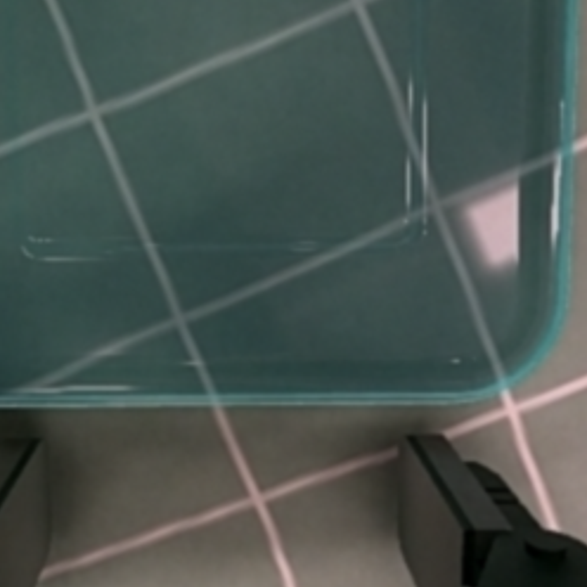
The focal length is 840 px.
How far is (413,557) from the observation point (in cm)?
14.5

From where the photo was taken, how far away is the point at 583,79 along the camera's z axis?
144mm

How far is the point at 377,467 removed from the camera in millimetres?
154

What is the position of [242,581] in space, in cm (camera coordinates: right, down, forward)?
(-1.0, 5.2, 15.6)

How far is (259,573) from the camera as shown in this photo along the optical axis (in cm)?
15.6

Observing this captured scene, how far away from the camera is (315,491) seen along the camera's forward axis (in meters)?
0.15

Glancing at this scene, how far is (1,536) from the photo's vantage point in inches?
4.64

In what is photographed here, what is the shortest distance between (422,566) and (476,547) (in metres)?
0.02

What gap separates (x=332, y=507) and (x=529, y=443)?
3.6 centimetres

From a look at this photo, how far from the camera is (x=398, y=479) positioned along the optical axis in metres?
0.15

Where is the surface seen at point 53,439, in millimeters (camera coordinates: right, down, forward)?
(-43, 26, 148)

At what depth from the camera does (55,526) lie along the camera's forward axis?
0.15m

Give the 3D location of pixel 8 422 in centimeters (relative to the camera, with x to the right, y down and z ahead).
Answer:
(-5.1, 2.3, 14.7)

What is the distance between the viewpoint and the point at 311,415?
0.497 feet
